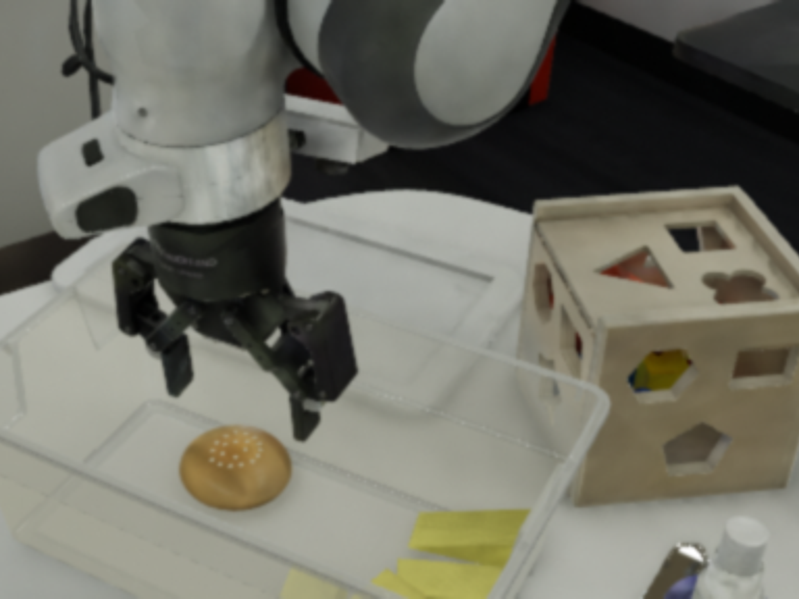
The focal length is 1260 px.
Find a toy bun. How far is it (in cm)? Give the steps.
Location: (225, 477)
Edge pixels: (178, 467), (290, 467)
Apparent size = 290 - 178 = 112 px
Real size ~ 7.1 cm
Depth = focal length * real size / apparent size = 1260 * 7.1 / 112 = 79.9 cm
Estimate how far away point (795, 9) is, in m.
1.078
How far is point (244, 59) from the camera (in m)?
0.592
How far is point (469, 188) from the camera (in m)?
2.608
